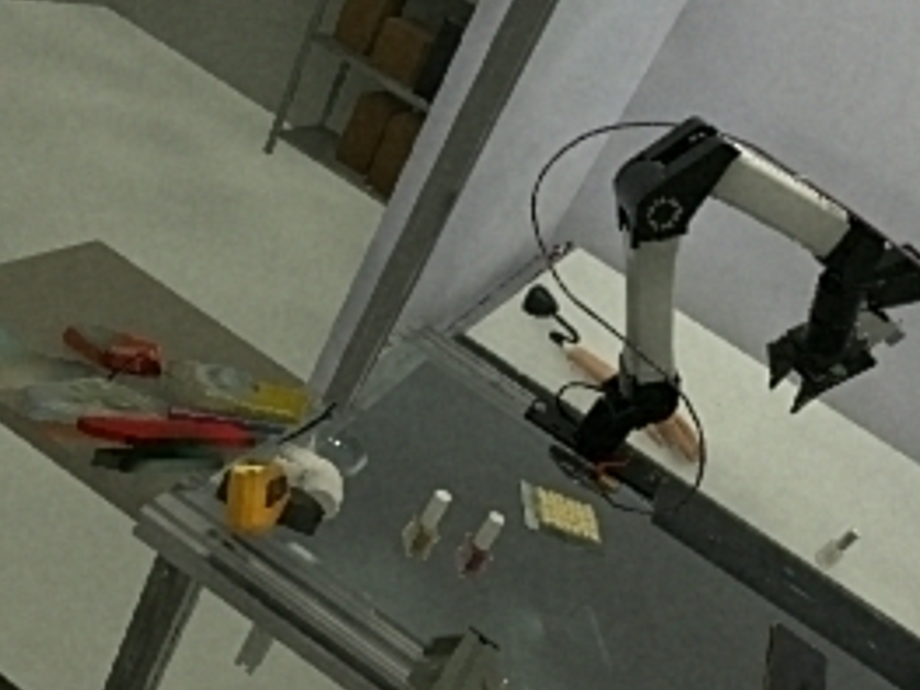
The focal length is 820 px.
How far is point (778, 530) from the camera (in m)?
1.187
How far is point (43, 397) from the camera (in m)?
0.713
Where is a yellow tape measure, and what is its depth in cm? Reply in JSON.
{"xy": [260, 485], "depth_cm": 68.5}
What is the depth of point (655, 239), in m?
0.891
